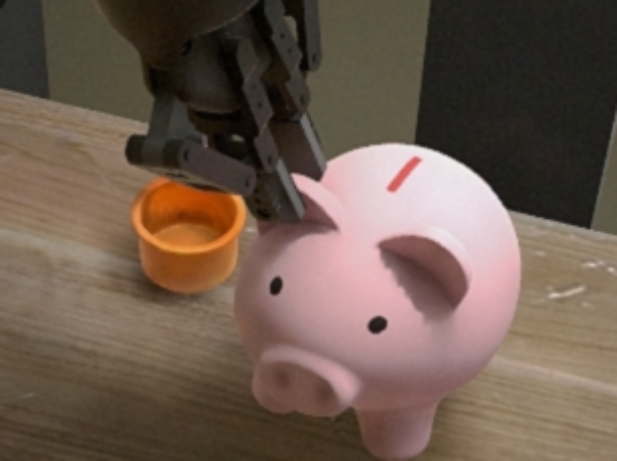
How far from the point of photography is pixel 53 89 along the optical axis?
2.33 metres

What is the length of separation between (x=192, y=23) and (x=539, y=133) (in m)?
0.64

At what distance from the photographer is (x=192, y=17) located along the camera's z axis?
0.60 meters

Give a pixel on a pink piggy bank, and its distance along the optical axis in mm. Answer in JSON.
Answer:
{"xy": [412, 325], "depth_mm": 710}

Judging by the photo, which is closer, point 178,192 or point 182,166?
point 182,166

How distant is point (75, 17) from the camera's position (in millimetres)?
2447

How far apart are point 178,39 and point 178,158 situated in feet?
0.14

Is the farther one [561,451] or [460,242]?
[561,451]

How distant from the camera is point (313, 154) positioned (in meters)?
0.72

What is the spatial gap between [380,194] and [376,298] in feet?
0.17

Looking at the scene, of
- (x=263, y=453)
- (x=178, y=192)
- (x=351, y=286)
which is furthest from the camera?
(x=178, y=192)

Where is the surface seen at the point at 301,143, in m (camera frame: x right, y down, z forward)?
(-0.003, -0.037, 0.712)

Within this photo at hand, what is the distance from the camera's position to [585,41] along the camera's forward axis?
1140 millimetres

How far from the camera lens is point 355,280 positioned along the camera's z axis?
0.71 meters

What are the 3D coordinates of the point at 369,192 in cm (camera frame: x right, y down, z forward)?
(2.7, -1.7, 73.2)

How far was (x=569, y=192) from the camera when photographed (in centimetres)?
123.7

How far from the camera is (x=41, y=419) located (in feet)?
2.72

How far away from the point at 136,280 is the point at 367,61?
1540mm
